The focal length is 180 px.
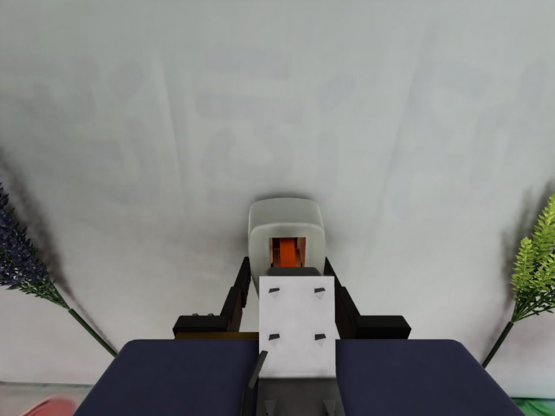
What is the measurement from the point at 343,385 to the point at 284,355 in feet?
0.07

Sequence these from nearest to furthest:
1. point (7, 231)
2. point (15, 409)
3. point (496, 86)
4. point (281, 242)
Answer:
point (281, 242) → point (496, 86) → point (7, 231) → point (15, 409)

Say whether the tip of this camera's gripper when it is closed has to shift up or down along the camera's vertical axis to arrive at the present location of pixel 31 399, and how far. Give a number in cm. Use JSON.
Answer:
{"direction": "down", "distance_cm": 25.9}

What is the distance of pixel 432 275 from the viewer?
218 millimetres

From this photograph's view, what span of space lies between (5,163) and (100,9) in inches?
6.76

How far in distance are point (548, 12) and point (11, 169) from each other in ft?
1.53

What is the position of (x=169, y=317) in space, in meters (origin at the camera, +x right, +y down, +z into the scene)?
(-0.148, 0.150, 0.248)

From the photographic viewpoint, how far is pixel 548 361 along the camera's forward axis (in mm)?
278

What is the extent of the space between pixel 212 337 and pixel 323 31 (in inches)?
8.23

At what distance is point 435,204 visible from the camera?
185mm

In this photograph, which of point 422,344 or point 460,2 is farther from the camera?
point 460,2

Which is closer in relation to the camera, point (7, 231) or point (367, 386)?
point (367, 386)

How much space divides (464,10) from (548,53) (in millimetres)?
78

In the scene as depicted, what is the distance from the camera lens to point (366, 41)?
137 millimetres

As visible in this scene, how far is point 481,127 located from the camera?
6.22 inches

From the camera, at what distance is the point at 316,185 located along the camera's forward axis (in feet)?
0.58

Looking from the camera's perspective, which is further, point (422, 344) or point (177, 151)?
point (177, 151)

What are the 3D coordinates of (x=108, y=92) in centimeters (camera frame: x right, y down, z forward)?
(-14.1, -9.6, 15.0)

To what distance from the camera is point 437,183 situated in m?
0.18

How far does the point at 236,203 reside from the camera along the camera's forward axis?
18.6 centimetres

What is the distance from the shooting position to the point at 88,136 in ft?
0.54

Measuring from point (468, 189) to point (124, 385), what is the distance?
0.28 m

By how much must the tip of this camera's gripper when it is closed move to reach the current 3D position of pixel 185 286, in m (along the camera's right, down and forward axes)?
(-0.123, 0.049, 0.070)

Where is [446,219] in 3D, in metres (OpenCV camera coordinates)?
(0.179, 0.012, 0.191)

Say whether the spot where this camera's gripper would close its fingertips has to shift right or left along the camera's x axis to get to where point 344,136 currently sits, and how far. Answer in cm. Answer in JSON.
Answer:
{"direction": "right", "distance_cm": 5.4}

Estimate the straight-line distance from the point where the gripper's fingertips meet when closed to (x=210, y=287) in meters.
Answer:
0.13

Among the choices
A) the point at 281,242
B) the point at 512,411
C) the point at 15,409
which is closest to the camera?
the point at 512,411
